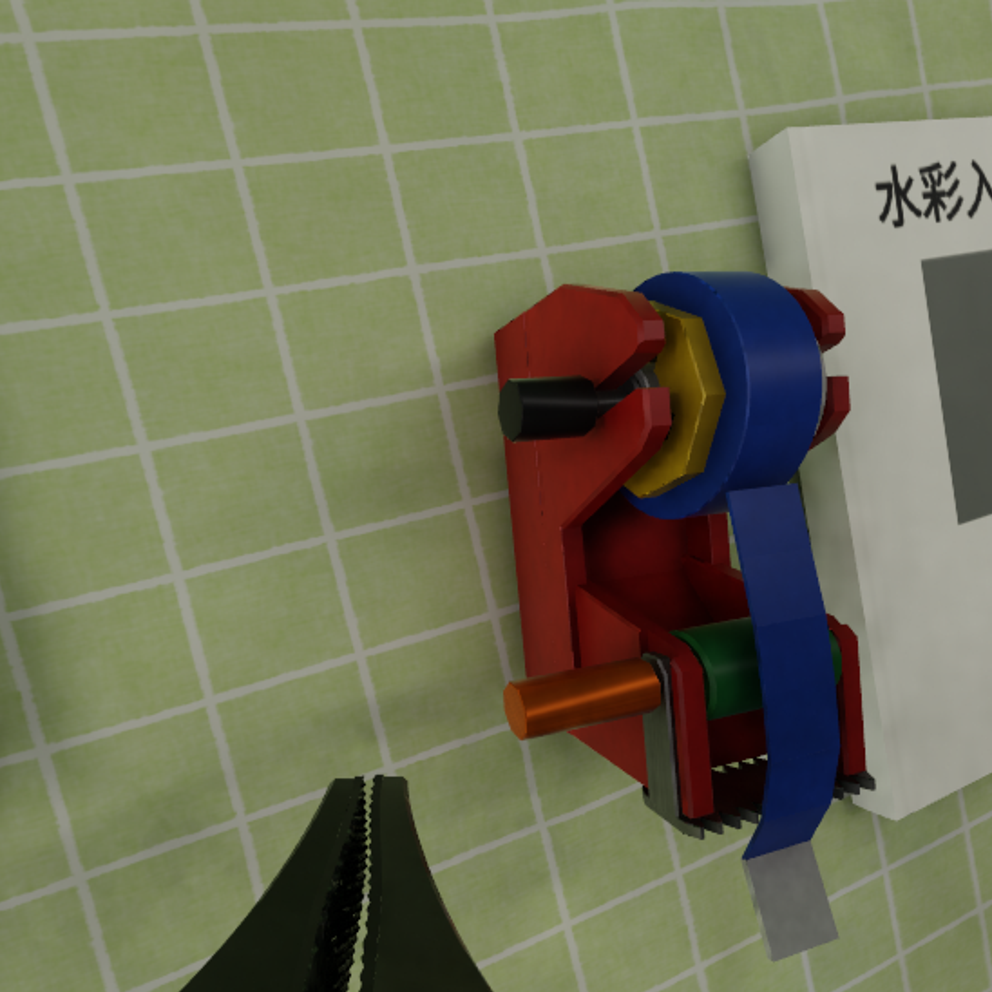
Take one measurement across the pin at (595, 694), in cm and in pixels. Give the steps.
Real size ≈ 3.6 cm
Edges: (505, 713), (660, 682)
Size in the image = √((660 − 505)² + (713 − 682)²) = 158 px
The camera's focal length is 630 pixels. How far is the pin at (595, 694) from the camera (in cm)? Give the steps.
Depth = focal length × real size ÷ size in the image = 630 × 3.6 ÷ 158 = 14.4 cm
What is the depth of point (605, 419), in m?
0.15
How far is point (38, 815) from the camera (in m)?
0.18
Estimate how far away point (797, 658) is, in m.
0.14
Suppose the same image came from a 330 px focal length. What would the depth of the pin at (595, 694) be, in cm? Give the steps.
Depth = focal length × real size ÷ size in the image = 330 × 3.6 ÷ 158 = 7.5 cm
